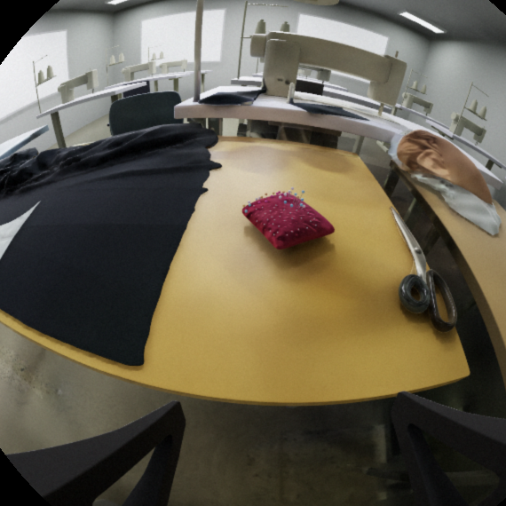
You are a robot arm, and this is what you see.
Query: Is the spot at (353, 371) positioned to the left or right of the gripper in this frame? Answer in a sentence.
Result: The spot at (353, 371) lies to the gripper's right.
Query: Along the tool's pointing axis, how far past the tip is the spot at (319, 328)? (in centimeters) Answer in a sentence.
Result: The approach-axis offset between the TCP and the spot at (319, 328) is 13.1 cm.
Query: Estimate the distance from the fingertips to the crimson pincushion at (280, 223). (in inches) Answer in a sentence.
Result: Measured at the fingertips, my distance to the crimson pincushion at (280, 223) is 8.2 in.
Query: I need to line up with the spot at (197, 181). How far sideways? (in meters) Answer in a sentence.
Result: The lateral move that lines the hand up with the spot at (197, 181) is 0.135 m to the left.
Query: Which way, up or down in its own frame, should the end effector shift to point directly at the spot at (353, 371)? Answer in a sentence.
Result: For pointing at the spot at (353, 371), the required vertical shift in the tool frame is down.
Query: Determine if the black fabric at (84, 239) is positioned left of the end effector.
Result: yes
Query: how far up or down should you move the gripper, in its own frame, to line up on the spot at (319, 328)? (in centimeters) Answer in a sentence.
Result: The gripper's vertical error to the spot at (319, 328), expressed in its own frame, is 2.5 cm down.
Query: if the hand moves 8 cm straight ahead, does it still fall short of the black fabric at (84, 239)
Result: yes
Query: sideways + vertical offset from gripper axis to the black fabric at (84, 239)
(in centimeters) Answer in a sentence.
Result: The in-plane displacement from the gripper axis to the black fabric at (84, 239) amounts to 26.7 cm to the left and 6.2 cm up.
